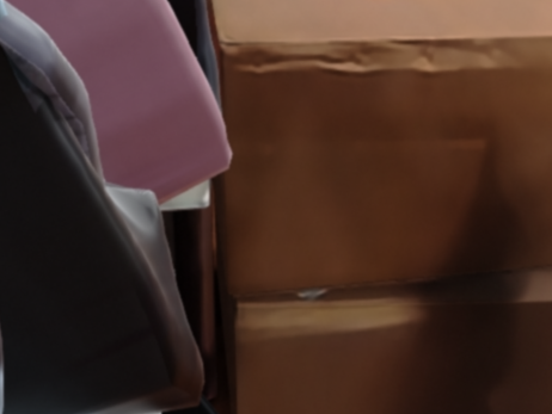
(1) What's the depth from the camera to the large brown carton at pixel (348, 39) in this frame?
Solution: 180 cm
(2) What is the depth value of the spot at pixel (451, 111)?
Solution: 186 cm
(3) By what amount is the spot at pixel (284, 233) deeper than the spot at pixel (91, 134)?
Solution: 140 cm
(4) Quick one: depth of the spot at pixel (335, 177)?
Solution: 189 cm
